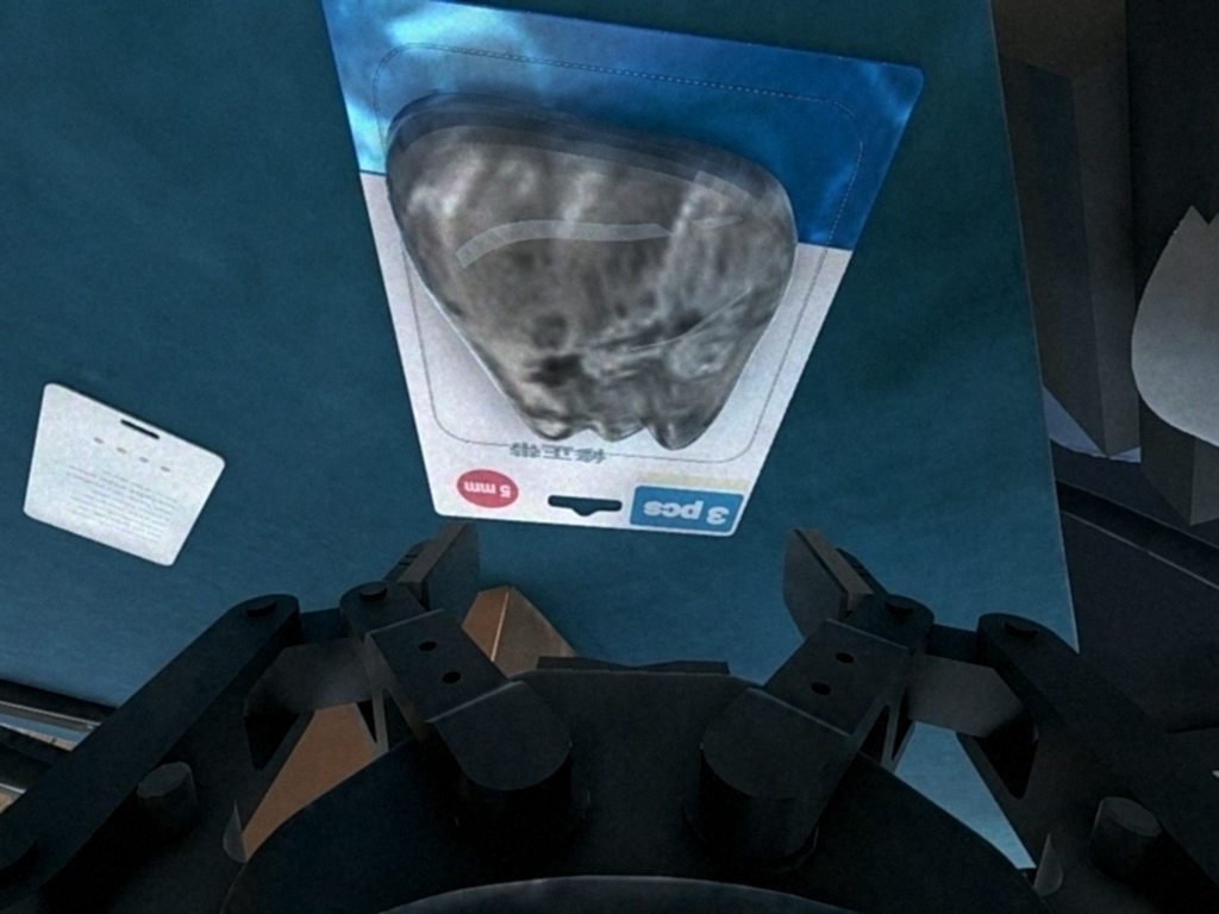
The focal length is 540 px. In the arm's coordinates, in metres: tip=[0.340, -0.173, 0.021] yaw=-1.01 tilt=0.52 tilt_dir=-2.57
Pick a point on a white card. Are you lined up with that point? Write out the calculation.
White card: at (89, 474)
Going straight down, the gripper lands at: (630, 431)
Offset right in the image ≈ -0.213 m
Offset up in the image ≈ -0.027 m
Image right, in the arm's axes = (cos(yaw), sin(yaw)) = (cos(-1.01), sin(-1.01)) = (0.532, -0.847)
Image up, in the arm's axes = (-sin(yaw), cos(yaw)) = (0.847, 0.532)
Move = offset right × image right + offset up × image up = -0.213 × (0.532, -0.847) + (-0.027) × (0.847, 0.532) = (-0.136, 0.166) m
Target = tip + move = (0.340, -0.173) + (-0.136, 0.166) = (0.204, -0.007) m
Distance to move = √((-0.136)² + 0.166²) = 0.215 m
Lined up (within 0.02 m)? 0.215 ≥ 0.02, so no
